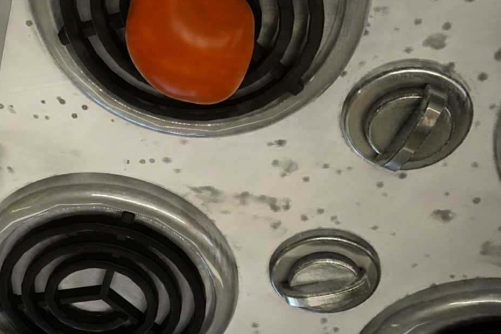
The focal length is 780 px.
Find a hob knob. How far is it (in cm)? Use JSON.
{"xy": [411, 137], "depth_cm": 31.1}
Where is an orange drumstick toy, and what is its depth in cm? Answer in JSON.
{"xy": [197, 19], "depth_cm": 26.8}
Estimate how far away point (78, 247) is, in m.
0.364
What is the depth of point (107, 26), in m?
0.300
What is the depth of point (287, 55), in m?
0.312
